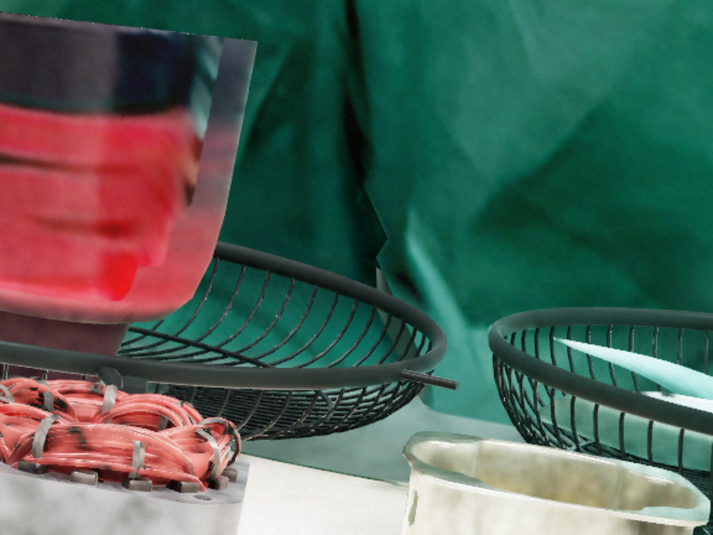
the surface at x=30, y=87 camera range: 41.2 inches
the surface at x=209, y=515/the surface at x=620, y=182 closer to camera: the surface at x=209, y=515
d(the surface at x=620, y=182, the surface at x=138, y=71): 10.2 inches
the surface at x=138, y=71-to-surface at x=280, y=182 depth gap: 7.8 inches
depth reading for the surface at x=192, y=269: 42.8 inches
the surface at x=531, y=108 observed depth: 48.4 inches
